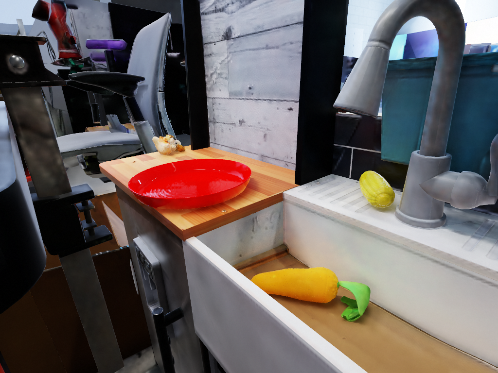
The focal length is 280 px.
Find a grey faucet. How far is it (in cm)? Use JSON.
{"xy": [371, 76], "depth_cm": 22.5}
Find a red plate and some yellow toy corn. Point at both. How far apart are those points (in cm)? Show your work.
Red plate: at (173, 182), depth ≈ 45.5 cm
Yellow toy corn: at (374, 191), depth ≈ 33.6 cm
Gap across the image ≈ 27.2 cm
Depth gap = 45.5 − 33.6 = 11.9 cm
Straight-line distance = √(gap across the image² + depth gap²) = √(27.2² + 11.9²) = 29.7 cm
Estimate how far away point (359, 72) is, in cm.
22.9
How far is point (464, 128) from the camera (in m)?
0.289
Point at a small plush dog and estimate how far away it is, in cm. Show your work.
Location: (161, 146)
Opposite edges: (155, 146), (180, 142)
Apparent span = √((180 − 155)² + (146 − 142)²) = 25 px
Physical span ≈ 5.7 cm
Depth = focal length × physical span / apparent span = 280 × 5.7 / 25 = 63.8 cm
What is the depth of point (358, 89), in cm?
22.8
